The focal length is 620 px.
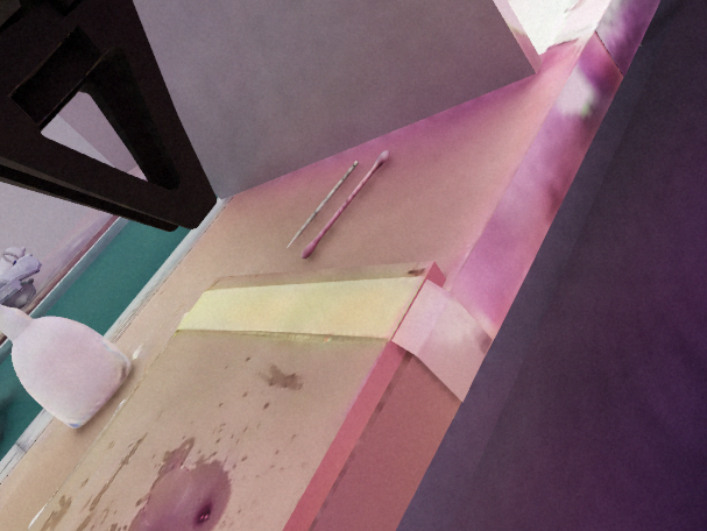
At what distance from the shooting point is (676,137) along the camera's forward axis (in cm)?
148.4

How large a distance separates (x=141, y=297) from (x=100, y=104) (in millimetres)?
253

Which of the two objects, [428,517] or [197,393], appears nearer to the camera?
[197,393]

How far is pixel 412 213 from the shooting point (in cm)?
25.3

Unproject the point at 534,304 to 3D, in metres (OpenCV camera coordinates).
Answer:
(0.403, 0.087, 1.409)

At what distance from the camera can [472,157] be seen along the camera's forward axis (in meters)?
0.252

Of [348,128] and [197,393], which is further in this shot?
[348,128]

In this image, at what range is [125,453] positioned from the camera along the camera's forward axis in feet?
0.813

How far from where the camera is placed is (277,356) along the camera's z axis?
221 mm

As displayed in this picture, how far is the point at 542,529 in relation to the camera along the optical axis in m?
1.020

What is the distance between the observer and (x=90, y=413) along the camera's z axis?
340 millimetres

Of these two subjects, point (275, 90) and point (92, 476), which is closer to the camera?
point (92, 476)

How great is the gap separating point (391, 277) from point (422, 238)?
31mm

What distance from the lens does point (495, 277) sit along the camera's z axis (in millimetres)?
209

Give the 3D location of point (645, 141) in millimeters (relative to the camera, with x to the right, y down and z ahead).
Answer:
(717, -305, 1552)

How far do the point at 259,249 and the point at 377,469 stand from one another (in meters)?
0.200

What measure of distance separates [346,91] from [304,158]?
0.260ft
